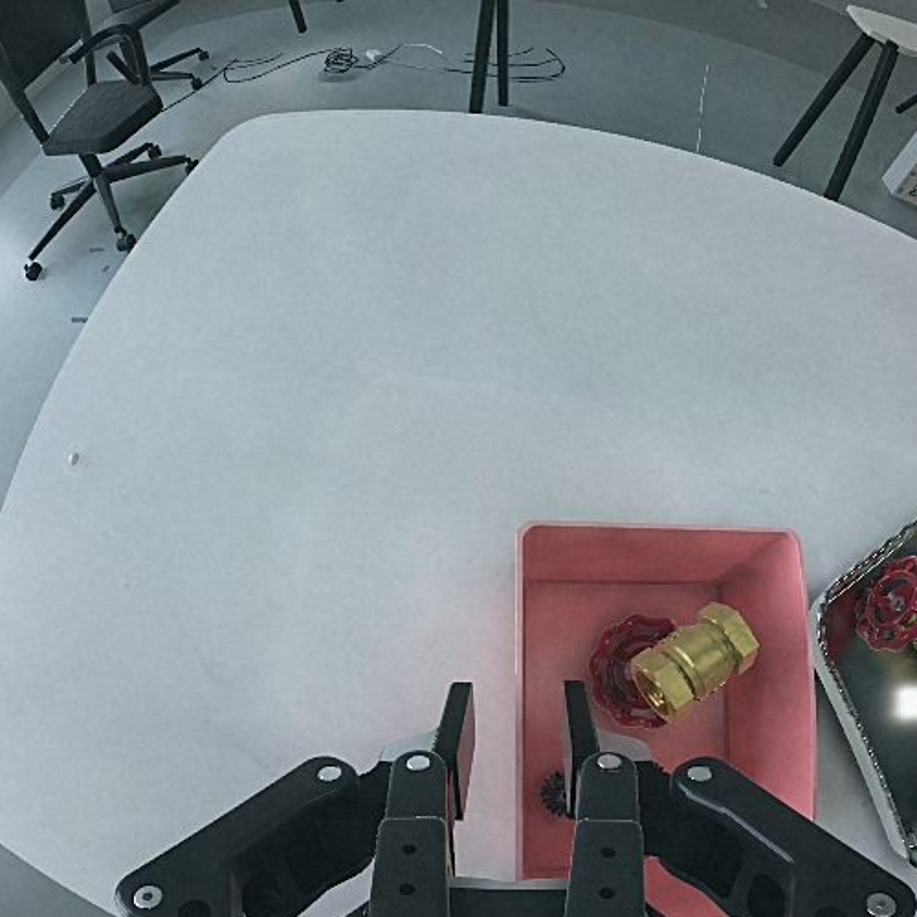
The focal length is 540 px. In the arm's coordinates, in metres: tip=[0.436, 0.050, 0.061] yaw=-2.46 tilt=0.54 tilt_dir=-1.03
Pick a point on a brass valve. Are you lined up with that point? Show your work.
Brass valve: pixel (723, 633)
Spot straight below the gripper: (517, 709)
Error right in the image ≈ 0.065 m
Error up in the image ≈ 0.022 m
Image right, in the arm's axes = (cos(yaw), sin(yaw)) = (cos(-2.46), sin(-2.46)) = (-0.777, -0.630)
Image up, in the arm's axes = (-sin(yaw), cos(yaw)) = (0.630, -0.777)
Move = error right × image right + error up × image up = 0.065 × (-0.777, -0.630) + 0.022 × (0.630, -0.777) = (-0.037, -0.058) m
New position = tip + move = (0.436, 0.050) + (-0.037, -0.058) = (0.399, -0.008) m
Length of the move = √((-0.037)² + (-0.058)²) = 0.069 m
Lined up (within 0.02 m)? 0.069 ≥ 0.02, so no
